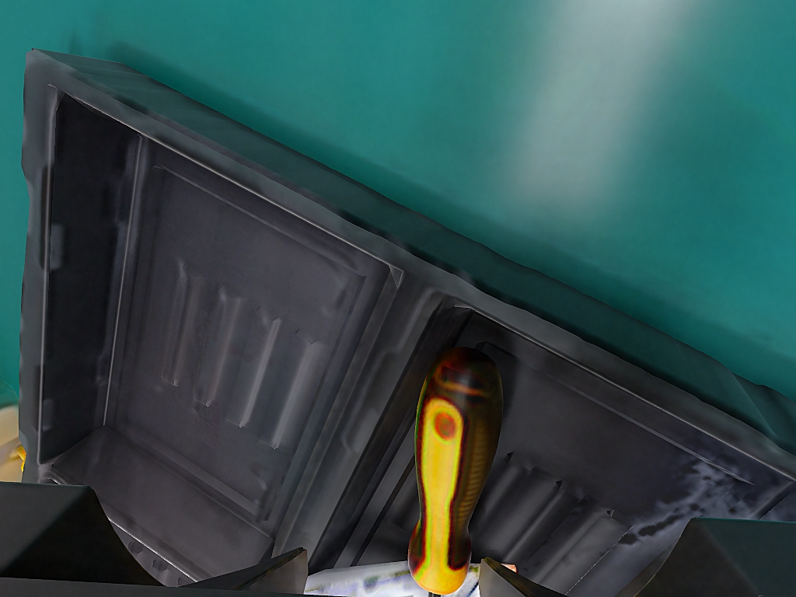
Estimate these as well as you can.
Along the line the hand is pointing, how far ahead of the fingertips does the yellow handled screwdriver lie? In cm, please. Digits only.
3.1
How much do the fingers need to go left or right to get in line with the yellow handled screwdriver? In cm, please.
2.6 to the right
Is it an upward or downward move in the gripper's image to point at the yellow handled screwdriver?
up
